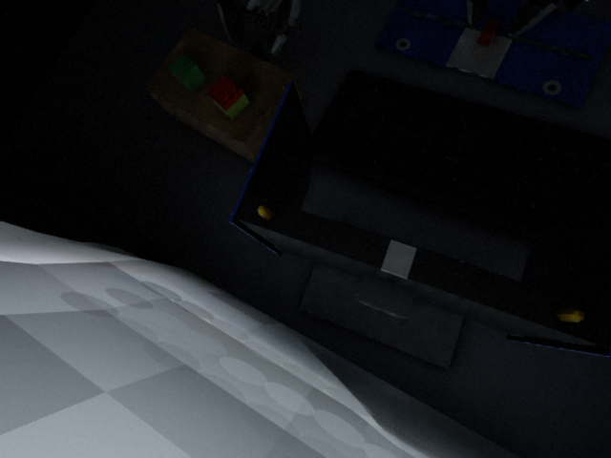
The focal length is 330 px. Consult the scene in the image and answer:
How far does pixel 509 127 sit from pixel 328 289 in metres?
0.296

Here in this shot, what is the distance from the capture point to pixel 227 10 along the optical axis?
45.6cm

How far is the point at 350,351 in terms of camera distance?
40.0 cm

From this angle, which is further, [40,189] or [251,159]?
[40,189]

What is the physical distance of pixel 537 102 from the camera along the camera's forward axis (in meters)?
0.429

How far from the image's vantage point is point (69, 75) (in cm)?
60.3

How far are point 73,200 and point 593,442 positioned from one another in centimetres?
73.5

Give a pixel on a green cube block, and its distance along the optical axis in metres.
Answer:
(190, 81), 0.435 metres

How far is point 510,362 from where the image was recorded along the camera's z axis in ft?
1.201

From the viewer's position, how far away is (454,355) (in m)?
0.378

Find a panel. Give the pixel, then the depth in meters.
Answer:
(279,167), 0.308 meters

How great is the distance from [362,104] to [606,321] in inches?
13.72

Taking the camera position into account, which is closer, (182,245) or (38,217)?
(38,217)

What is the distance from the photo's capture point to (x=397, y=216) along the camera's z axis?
428mm

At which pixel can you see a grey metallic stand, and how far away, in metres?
(383, 290), 0.275 metres

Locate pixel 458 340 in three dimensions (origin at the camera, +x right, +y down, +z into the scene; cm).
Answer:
(17.5, 12.7, 38.1)

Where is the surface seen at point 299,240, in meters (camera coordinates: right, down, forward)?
(-0.005, 0.009, 0.246)

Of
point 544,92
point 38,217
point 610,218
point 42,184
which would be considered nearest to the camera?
point 610,218

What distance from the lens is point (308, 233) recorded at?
244mm

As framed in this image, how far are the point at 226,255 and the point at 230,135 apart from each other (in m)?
0.159
